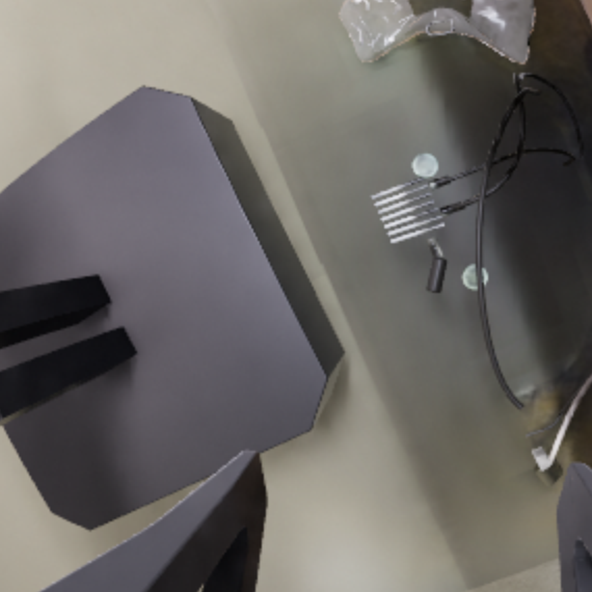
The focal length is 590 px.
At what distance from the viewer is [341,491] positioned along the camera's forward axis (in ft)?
3.79

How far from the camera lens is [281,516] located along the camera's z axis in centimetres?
118.8

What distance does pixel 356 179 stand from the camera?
1088 mm

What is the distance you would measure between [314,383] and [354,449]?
1.058ft

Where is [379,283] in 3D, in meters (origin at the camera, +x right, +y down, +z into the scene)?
(0.154, -0.024, 1.098)

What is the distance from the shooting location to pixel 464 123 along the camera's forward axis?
1.04 m

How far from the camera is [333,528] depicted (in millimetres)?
1167

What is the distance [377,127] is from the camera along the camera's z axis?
1071mm

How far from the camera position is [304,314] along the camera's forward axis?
92.5 centimetres

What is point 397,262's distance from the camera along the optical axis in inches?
42.80

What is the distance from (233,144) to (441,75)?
1.309ft

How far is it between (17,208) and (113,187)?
19.7cm

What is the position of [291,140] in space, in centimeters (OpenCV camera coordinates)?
(-1.4, -29.5, 110.6)

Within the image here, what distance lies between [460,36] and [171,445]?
0.89 m

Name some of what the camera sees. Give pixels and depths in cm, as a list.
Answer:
- clear plastic bag [495,25]: 96.3 cm
